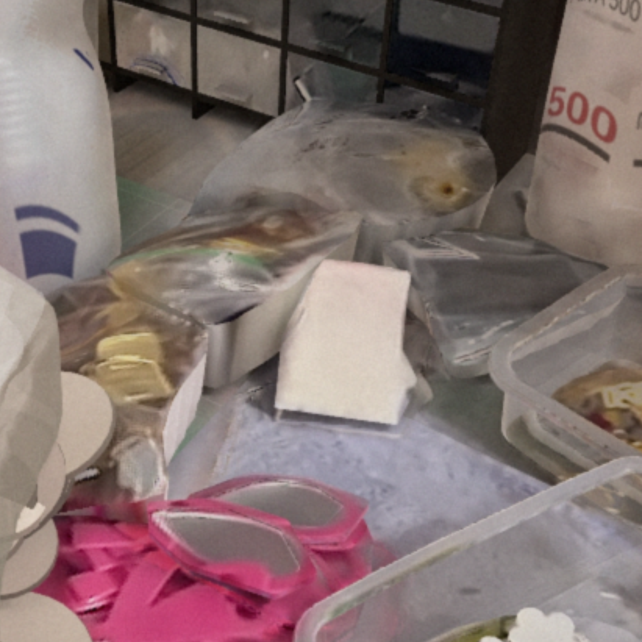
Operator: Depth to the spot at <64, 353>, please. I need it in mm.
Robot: 381
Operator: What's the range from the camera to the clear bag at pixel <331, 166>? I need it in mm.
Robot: 471
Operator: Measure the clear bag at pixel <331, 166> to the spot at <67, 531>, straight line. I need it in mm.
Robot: 210
